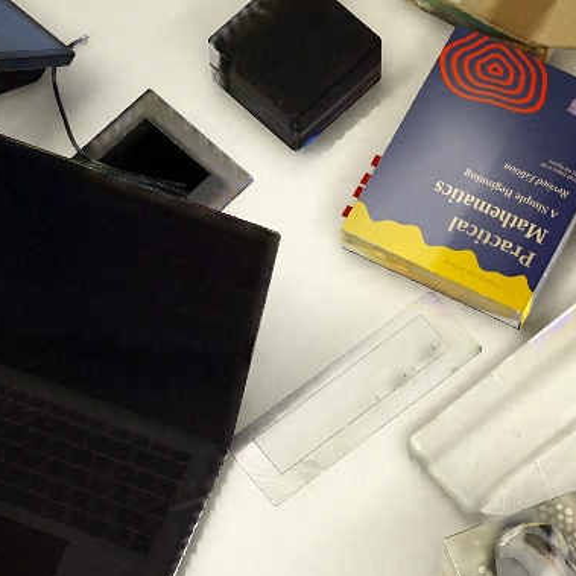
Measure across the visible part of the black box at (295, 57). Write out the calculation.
True span: about 13.4 cm
Endpoints: (244, 7), (347, 109)
Apparent span = sqrt((347 - 244)^2 + (109 - 7)^2) = 145 px
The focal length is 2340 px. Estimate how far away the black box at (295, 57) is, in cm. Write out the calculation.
Depth = focal length * true span / apparent span = 2340 * 13.4 / 145 = 216.2 cm
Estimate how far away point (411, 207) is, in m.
2.124
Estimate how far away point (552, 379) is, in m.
2.091
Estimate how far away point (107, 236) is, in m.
2.004
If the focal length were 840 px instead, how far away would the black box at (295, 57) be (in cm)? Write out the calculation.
Depth = focal length * true span / apparent span = 840 * 13.4 / 145 = 77.6 cm
